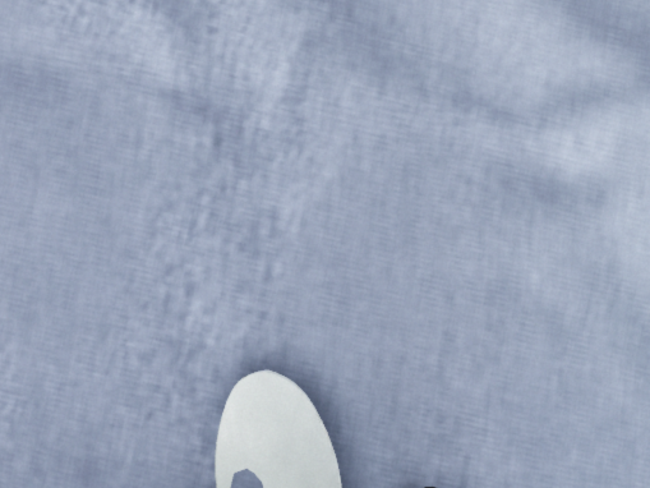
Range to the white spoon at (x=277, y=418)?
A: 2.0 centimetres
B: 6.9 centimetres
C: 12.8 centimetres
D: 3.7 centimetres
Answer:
C
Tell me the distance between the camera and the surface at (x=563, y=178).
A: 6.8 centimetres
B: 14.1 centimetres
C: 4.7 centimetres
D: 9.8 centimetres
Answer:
B
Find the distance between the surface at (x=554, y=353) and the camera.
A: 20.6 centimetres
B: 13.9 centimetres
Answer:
B
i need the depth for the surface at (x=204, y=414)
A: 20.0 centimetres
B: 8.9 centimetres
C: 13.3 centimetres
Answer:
C
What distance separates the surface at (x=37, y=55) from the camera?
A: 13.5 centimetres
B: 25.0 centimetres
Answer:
A
